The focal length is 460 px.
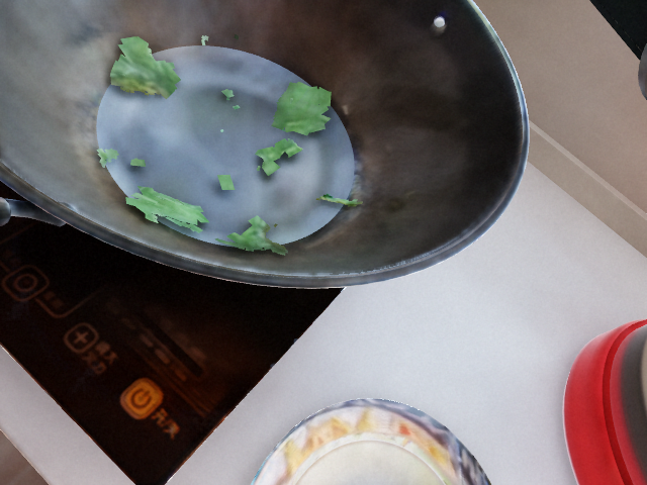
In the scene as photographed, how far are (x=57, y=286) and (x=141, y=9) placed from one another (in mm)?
226

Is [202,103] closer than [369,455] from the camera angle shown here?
No

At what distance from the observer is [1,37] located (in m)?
0.265

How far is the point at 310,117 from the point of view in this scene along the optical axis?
40.9cm

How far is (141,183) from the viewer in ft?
1.070

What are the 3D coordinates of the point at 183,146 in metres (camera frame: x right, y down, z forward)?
(-0.108, -0.075, 0.357)

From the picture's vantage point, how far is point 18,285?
272 millimetres

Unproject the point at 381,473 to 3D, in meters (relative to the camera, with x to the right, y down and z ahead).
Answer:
(0.042, 0.166, 0.332)

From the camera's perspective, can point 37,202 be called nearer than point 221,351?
Yes

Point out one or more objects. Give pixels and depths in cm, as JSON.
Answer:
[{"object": "green leafy vegetable", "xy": [302, 96], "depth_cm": 41.4}]

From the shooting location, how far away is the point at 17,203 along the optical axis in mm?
169

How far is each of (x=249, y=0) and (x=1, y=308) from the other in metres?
0.307

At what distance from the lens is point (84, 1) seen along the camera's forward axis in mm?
327

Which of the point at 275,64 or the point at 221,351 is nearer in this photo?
the point at 221,351

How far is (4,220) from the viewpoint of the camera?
0.528 feet

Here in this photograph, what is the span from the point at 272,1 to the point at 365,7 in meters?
0.081

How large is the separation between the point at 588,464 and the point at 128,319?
362mm

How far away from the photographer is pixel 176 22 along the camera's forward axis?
383 mm
